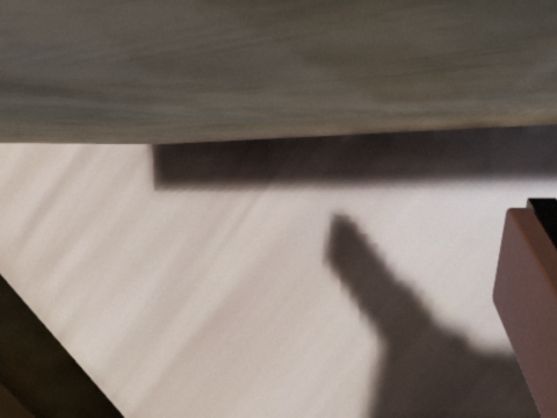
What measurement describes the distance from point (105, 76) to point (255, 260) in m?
0.184

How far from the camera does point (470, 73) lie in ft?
0.220

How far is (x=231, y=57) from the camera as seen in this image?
5.2 centimetres

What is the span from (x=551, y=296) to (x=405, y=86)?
0.029 metres

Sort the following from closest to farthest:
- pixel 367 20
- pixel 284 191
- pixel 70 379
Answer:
pixel 367 20 → pixel 284 191 → pixel 70 379

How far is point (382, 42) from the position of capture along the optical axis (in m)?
0.047

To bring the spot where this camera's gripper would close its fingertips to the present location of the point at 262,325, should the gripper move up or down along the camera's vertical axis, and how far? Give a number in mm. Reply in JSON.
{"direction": "down", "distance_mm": 31}

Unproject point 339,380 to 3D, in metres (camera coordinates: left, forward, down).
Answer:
(-0.019, 0.231, 0.052)

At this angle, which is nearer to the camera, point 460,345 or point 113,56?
point 113,56

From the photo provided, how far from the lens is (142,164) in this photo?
0.260 metres

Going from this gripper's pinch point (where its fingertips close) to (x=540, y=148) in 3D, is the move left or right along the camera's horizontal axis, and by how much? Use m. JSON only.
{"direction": "right", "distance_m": 0.076}

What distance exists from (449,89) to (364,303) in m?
0.149

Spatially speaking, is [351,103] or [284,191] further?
[284,191]

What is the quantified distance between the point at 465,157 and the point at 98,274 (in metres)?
0.138

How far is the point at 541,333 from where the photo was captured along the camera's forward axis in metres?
0.087

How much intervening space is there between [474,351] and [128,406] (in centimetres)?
12.7

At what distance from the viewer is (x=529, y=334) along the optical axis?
0.297 ft

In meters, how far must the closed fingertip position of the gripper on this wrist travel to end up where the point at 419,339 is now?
0.129

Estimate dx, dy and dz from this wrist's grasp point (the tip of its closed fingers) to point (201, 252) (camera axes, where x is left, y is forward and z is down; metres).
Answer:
(0.018, 0.148, 0.008)

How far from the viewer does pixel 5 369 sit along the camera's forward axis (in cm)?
51.0

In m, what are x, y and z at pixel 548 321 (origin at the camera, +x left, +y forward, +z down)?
(-0.030, 0.084, 0.012)

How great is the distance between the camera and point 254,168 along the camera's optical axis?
240mm

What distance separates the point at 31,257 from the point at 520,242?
0.753 ft

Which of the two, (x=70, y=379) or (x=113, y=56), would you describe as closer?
(x=113, y=56)

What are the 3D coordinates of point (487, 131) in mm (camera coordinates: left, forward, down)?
(-57, 206, -21)

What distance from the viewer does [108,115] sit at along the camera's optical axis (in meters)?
0.105

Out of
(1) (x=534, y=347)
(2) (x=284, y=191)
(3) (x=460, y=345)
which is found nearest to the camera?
(1) (x=534, y=347)
